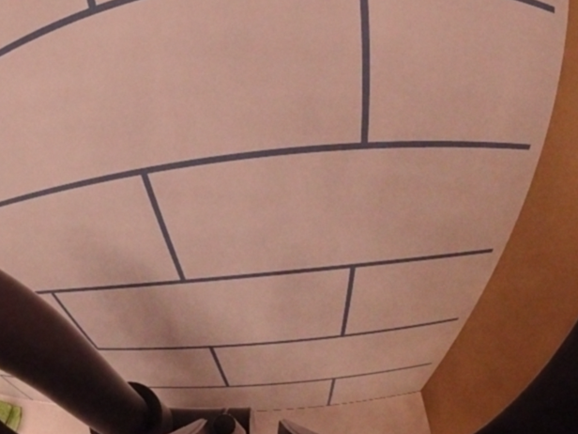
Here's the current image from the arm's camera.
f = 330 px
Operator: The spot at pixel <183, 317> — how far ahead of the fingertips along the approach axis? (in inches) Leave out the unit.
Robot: 0.8
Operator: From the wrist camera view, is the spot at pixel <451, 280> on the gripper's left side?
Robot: No.
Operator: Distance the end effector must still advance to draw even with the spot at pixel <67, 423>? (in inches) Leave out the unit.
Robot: 1.9
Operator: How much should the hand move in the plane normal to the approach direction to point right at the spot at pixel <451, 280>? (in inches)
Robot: right: 2.8, up: 2.0
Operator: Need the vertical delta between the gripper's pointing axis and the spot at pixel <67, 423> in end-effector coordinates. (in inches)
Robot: down: 2.7
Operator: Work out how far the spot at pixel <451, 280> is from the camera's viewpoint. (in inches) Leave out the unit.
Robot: 3.8
